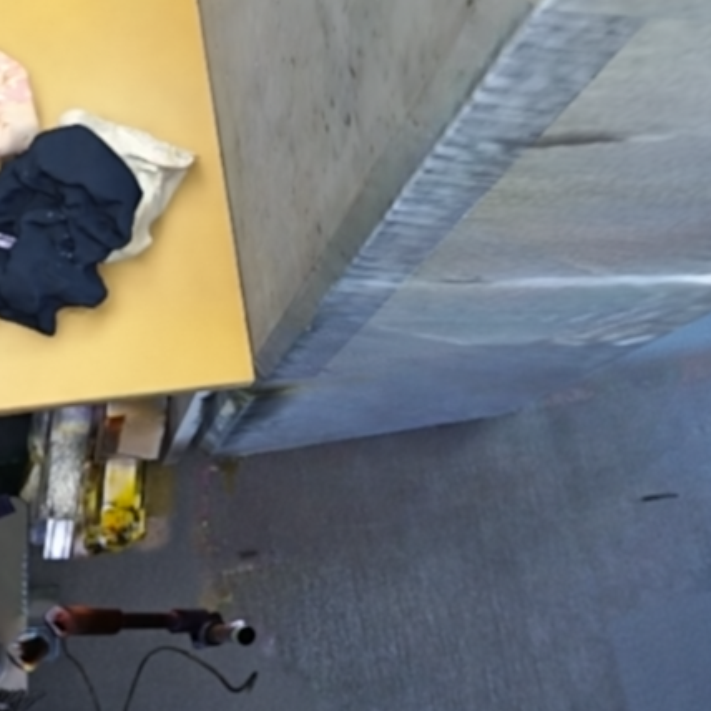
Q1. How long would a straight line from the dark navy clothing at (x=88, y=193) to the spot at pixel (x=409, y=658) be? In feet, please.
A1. They're about 4.1ft apart.

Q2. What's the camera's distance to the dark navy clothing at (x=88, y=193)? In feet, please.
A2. It's roughly 3.6ft from the lens.

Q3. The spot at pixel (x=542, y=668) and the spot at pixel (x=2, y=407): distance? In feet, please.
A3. Straight line: 4.6ft.

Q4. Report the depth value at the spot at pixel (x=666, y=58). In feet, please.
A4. Close to 1.8ft.

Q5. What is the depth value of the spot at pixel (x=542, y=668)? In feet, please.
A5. That's 6.4ft.

